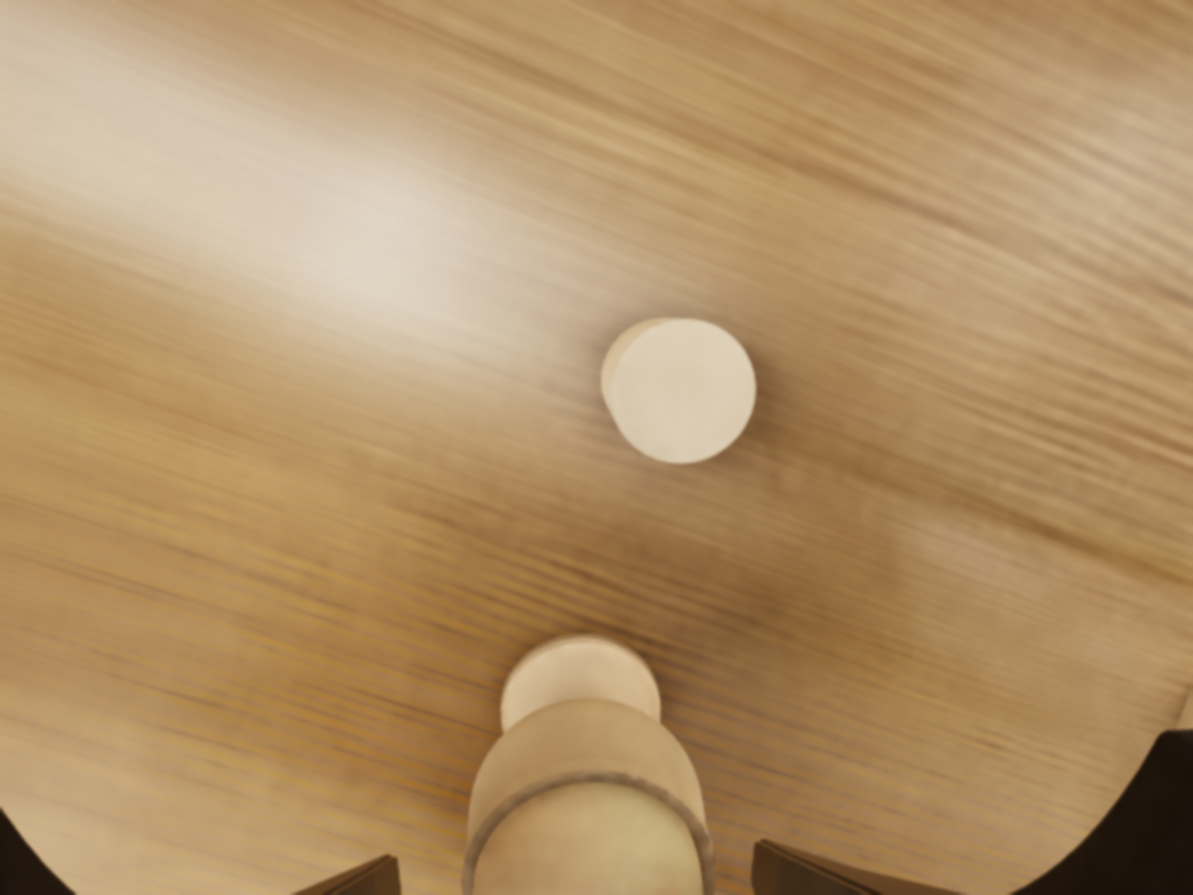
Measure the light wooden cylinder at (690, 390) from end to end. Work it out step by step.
Physical size: about 3.2 cm
Endpoints: (602, 390), (756, 390)
Size in pixels = 756 - 602 = 154 px
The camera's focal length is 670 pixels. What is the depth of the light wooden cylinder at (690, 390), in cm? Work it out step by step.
Depth = focal length * physical size / size in pixels = 670 * 3.2 / 154 = 13.9 cm
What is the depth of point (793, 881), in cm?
11.8
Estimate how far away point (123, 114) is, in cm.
14.5
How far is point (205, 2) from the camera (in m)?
0.141
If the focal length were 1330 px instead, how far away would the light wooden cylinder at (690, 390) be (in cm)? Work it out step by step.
Depth = focal length * physical size / size in pixels = 1330 * 3.2 / 154 = 27.6 cm
